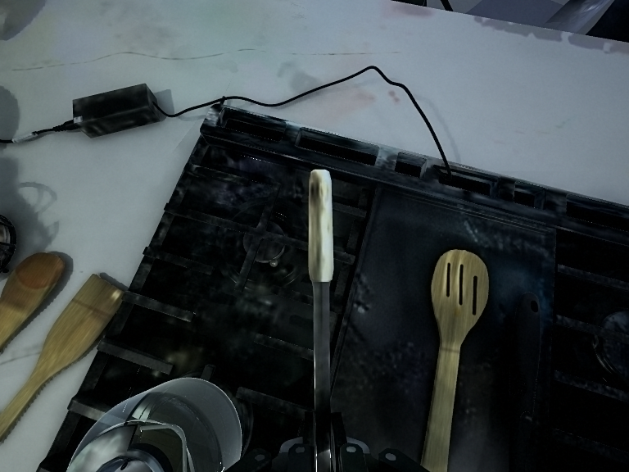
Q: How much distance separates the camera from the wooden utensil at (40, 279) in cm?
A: 34.2 centimeters
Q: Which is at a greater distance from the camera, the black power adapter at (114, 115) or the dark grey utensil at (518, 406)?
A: the black power adapter
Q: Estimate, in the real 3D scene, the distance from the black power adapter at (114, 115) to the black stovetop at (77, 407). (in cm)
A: 37.6 centimeters
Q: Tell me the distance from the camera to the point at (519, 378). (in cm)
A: 27.2 centimeters
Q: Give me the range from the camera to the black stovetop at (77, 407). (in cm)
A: 27.9 centimeters
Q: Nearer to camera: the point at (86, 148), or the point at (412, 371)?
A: the point at (412, 371)
